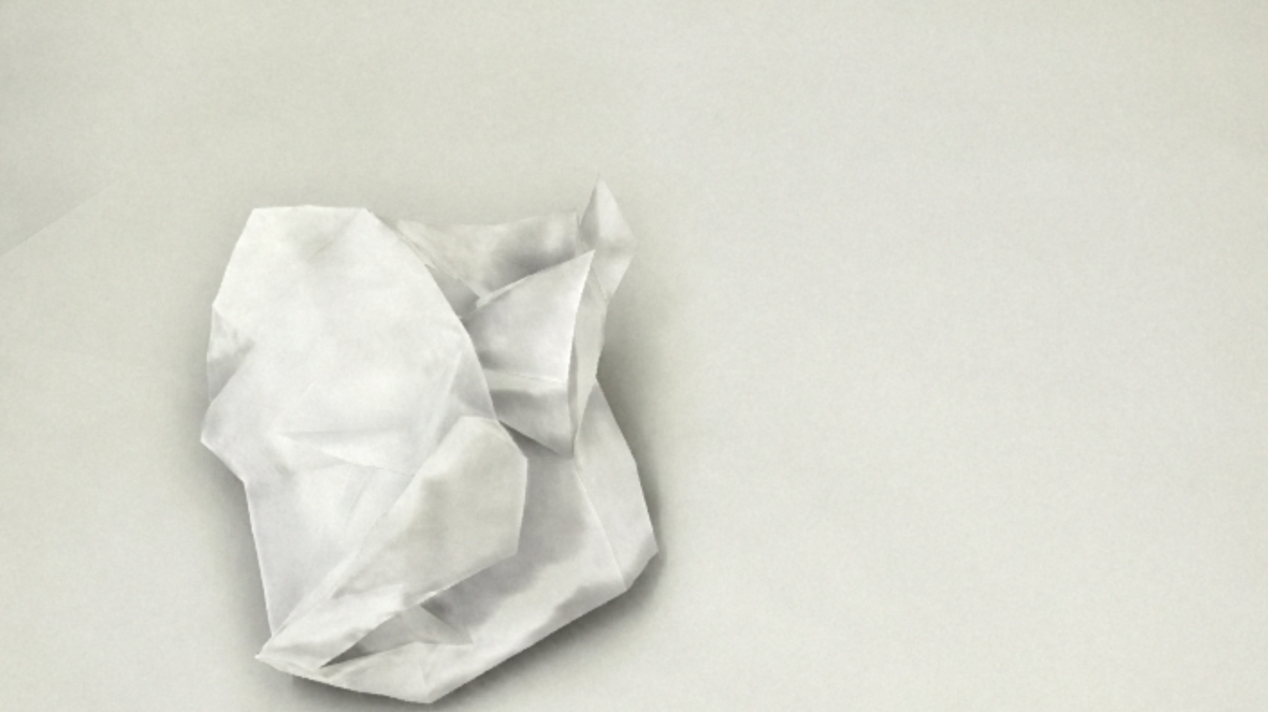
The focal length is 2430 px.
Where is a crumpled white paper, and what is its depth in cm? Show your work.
Position in the image: (428, 425)
Opposite edges: (407, 221), (456, 688)
Span in the image = sqrt((456 - 407)**2 + (688 - 221)**2) = 470 px
True span ~ 7.7 cm
Distance = focal length * true span / span in the image = 2430 * 7.7 / 470 = 39.8 cm
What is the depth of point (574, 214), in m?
0.40
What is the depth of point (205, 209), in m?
0.45
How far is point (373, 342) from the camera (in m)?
0.38
